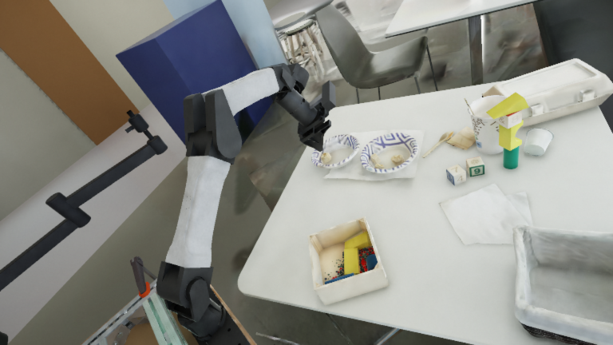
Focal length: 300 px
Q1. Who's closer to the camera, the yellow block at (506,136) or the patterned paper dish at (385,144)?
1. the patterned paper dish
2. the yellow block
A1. 2. the yellow block

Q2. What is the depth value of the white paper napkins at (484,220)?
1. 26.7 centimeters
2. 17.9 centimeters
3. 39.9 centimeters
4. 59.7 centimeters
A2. 4. 59.7 centimeters

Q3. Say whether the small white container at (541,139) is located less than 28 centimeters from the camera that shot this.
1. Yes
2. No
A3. 2. No

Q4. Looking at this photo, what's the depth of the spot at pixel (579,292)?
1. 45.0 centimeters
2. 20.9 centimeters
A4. 1. 45.0 centimeters

